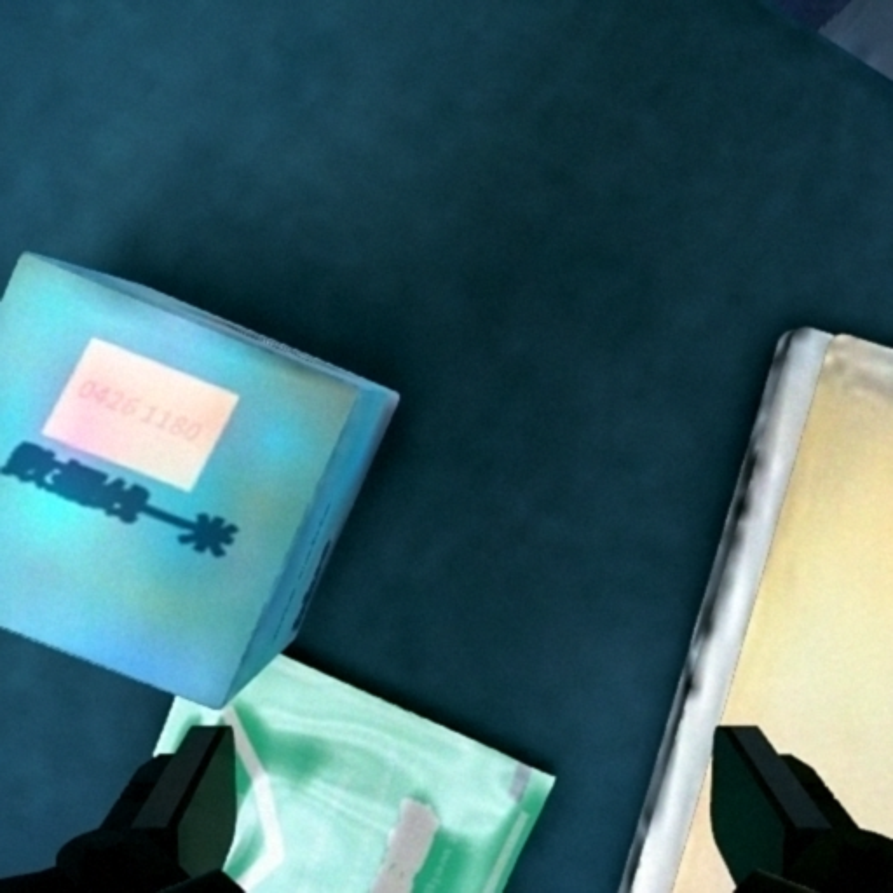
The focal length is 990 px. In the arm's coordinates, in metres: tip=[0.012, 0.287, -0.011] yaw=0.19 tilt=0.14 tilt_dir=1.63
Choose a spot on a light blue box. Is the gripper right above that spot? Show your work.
Light blue box: at (178, 483)
Going straight down, the gripper lands at: (458, 661)
Gap right in the image ≈ -0.059 m
Gap up in the image ≈ 0.050 m
Image right, in the arm's axes = (cos(yaw), sin(yaw)) = (cos(0.19), sin(0.19)) = (0.982, 0.189)
Image up, in the arm's axes = (-sin(yaw), cos(yaw)) = (-0.189, 0.982)
Move = gap right × image right + gap up × image up = -0.059 × (0.982, 0.189) + 0.050 × (-0.189, 0.982) = (-0.067, 0.038) m
New position = tip + move = (0.012, 0.287) + (-0.067, 0.038) = (-0.055, 0.325) m
Distance to move = √((-0.067)² + 0.038²) = 0.077 m
Lined up (within 0.02 m)? 0.077 ≥ 0.02, so no
